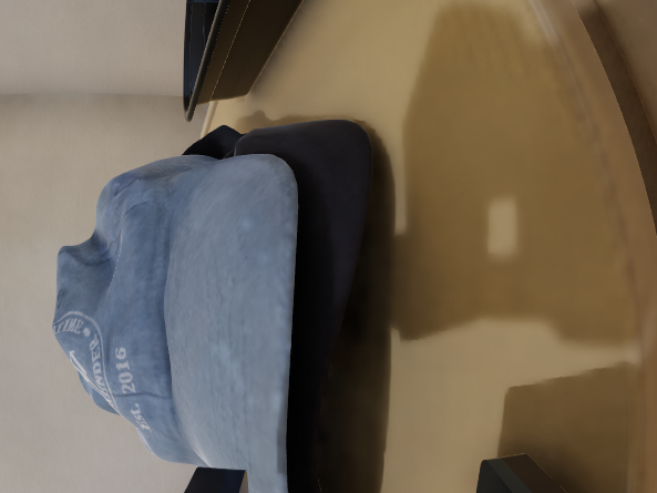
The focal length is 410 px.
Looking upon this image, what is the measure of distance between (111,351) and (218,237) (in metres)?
0.077

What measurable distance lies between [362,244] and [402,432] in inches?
2.22

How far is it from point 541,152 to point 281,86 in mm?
161

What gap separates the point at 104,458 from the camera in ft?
1.467

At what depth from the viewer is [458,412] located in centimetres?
8.4

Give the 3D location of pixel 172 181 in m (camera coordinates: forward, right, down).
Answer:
(0.175, -0.070, -0.029)

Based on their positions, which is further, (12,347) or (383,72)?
(12,347)

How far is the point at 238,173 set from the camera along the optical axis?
13.8 cm

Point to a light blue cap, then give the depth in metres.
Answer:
[216, 316], 0.098 metres

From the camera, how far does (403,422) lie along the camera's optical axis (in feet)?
0.336

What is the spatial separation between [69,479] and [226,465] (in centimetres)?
52.5

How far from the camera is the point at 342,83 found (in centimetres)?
13.6

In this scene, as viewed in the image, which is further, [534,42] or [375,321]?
[375,321]

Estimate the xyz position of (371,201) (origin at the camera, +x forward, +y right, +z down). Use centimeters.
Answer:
(11.9, 1.3, -1.3)

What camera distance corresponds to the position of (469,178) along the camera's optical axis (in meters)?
0.082

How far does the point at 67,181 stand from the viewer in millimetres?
492

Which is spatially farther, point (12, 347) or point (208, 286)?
point (12, 347)

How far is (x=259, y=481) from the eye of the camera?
0.260ft
